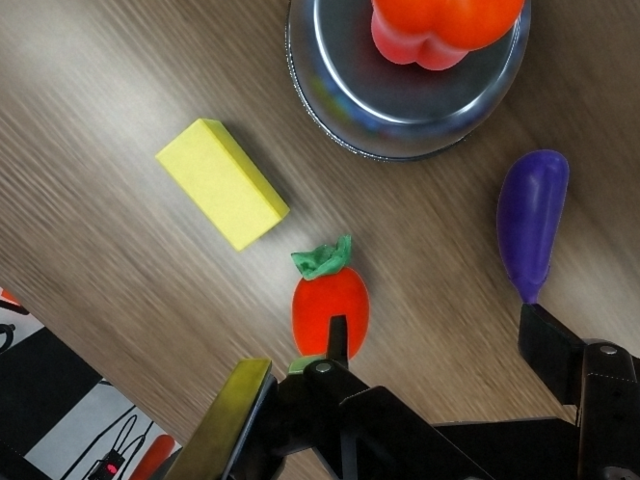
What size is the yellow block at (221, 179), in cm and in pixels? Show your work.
Physical size ~ 5.9 cm
Edges: (181, 133), (266, 231)
Size in the image = sqrt((266 - 181)**2 + (231 - 133)**2) = 130 px
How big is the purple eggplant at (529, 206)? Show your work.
Physical size ~ 7.4 cm
Edges: (513, 285), (542, 149)
Size in the image = sqrt((542 - 513)**2 + (285 - 149)**2) = 139 px
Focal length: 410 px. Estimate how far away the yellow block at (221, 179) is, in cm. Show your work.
Distance from the camera = focal length * physical size / size in the image = 410 * 5.9 / 130 = 18.6 cm
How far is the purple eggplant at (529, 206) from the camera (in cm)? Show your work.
Distance from the camera = focal length * physical size / size in the image = 410 * 7.4 / 139 = 21.8 cm
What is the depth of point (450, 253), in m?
0.24
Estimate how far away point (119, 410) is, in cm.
106.9
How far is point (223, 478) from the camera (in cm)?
7.5
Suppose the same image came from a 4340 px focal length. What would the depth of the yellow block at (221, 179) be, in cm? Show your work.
Distance from the camera = focal length * physical size / size in the image = 4340 * 5.9 / 130 = 197.0 cm
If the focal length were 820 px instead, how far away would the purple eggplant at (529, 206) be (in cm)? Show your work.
Distance from the camera = focal length * physical size / size in the image = 820 * 7.4 / 139 = 43.7 cm
